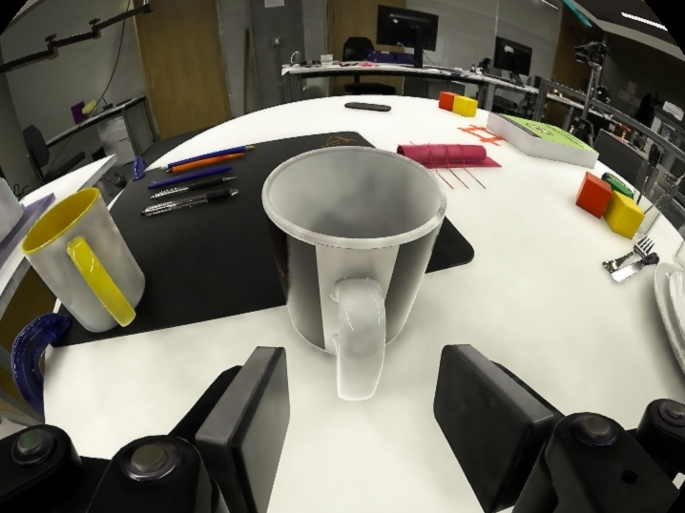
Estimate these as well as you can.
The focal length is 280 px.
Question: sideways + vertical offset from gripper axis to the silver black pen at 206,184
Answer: left 17.9 centimetres, up 10.8 centimetres

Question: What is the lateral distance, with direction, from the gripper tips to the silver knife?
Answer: right 31.7 centimetres

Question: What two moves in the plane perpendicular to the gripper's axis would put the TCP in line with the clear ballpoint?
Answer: left 18.6 centimetres, up 8.1 centimetres

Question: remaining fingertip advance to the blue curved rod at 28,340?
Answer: 6.0 centimetres

